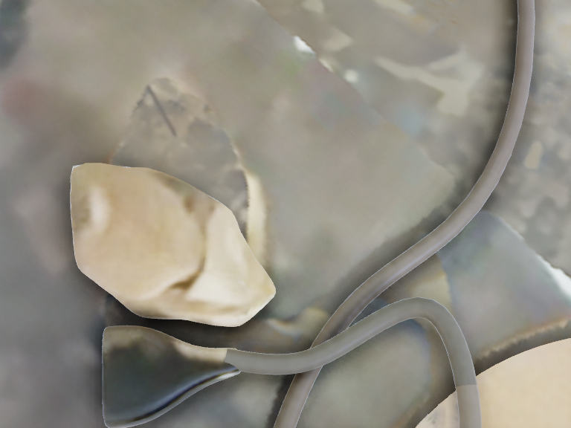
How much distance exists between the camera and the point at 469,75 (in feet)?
0.897

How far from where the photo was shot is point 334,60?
10.85 inches

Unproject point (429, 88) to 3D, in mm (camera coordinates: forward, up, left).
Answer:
(271, 50, -57)

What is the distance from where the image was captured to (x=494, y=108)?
26.7 cm

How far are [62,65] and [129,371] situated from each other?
132 millimetres

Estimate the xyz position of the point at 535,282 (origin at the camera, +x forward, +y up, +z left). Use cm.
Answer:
(23.9, -2.4, -8.8)

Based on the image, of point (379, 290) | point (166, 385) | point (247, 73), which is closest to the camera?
point (166, 385)

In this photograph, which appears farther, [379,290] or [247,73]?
[247,73]

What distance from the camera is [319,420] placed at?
220mm

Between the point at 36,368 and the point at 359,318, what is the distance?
11.0 cm

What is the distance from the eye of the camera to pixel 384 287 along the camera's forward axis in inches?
9.14

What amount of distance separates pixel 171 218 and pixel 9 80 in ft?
0.346

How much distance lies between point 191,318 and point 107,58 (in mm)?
117

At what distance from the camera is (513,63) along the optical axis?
276 mm

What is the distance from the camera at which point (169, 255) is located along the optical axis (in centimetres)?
21.4

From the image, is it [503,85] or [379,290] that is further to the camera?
[503,85]

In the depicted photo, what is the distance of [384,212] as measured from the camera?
0.249 meters
